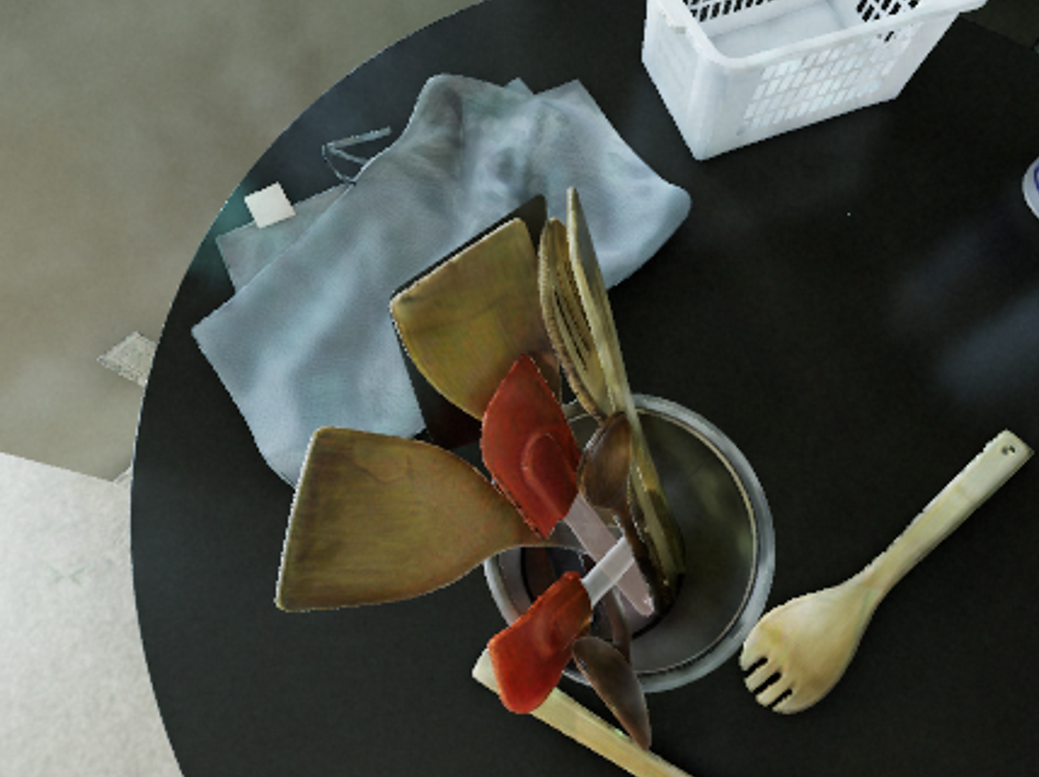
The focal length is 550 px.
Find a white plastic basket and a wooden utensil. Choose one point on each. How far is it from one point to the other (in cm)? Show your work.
White plastic basket: at (735, 85), depth ≈ 47.9 cm
Wooden utensil: at (388, 516), depth ≈ 20.6 cm
Offset across the image ≈ 38.3 cm
Depth offset = 47.9 - 20.6 = 27.3 cm
Total distance = √(offset across the image² + depth offset²) = √(38.3² + 27.3²) = 47.0 cm
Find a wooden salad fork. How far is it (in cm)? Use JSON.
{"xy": [795, 652], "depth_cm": 38.7}
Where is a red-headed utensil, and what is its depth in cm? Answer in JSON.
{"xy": [534, 449], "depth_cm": 24.6}
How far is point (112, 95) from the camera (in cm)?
68.7
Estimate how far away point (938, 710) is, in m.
0.39
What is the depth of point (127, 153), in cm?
74.2
